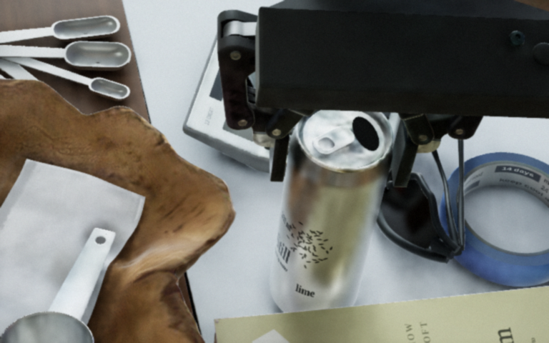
The silver measuring scoop at (x=66, y=309) sits 68.7 centimeters from the camera.
From the viewpoint of this photo, point (x=49, y=120) is 77.7 centimeters away.
Point (x=288, y=342) appears at a camera distance of 69.8 centimeters.
The camera's distance to point (x=474, y=141) comes out to 85.8 centimeters.
The direct distance between the silver measuring scoop at (x=66, y=309) and point (x=492, y=33) works out to 32.2 centimeters.
Measured from the camera, the closer of point (x=459, y=259) and point (x=249, y=27) is point (x=249, y=27).
Along the camera's viewing axis, point (x=492, y=33) is 47.7 centimeters out.
